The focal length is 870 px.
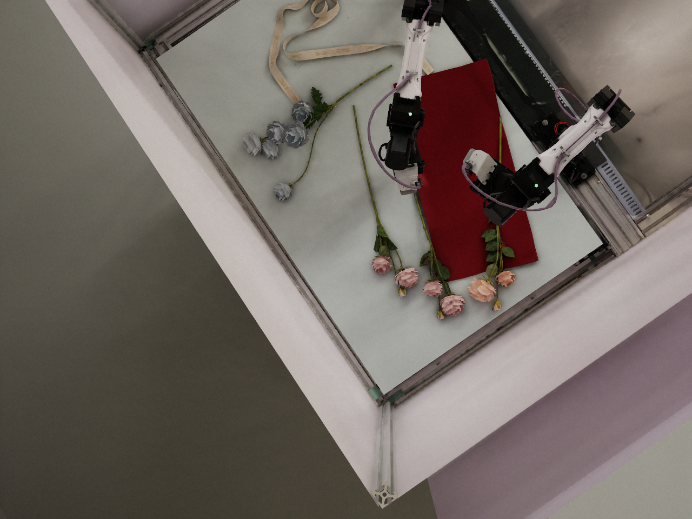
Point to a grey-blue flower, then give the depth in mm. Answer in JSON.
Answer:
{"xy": [300, 113], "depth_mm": 2314}

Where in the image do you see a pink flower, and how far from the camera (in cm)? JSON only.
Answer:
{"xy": [453, 308], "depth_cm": 227.8}

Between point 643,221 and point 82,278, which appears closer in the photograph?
point 643,221

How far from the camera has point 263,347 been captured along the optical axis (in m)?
3.128

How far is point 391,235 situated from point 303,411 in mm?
1011

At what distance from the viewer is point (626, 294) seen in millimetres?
1676

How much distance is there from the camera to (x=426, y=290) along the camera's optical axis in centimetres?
229.7

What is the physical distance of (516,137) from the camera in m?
2.346

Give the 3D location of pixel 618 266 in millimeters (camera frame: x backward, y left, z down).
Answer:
(-2141, -667, 17)

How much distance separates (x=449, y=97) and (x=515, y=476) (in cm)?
110.9

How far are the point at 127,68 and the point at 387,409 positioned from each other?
3.308 ft

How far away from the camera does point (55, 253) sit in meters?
3.180

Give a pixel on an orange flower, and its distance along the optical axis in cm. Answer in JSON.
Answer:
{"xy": [485, 292], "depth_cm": 226.5}

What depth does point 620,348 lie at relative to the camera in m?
2.071

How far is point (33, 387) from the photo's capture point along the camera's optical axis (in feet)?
10.360

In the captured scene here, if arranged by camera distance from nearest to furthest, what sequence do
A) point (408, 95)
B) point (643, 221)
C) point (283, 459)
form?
point (408, 95) < point (643, 221) < point (283, 459)

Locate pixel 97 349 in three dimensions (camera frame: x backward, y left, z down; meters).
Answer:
(-3.154, 0.899, 0.325)

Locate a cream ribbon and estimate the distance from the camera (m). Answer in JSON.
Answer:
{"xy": [285, 86], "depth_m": 2.378}

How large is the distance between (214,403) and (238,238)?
1464 millimetres

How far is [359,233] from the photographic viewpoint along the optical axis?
2.351 meters

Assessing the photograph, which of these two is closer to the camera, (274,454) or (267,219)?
(267,219)
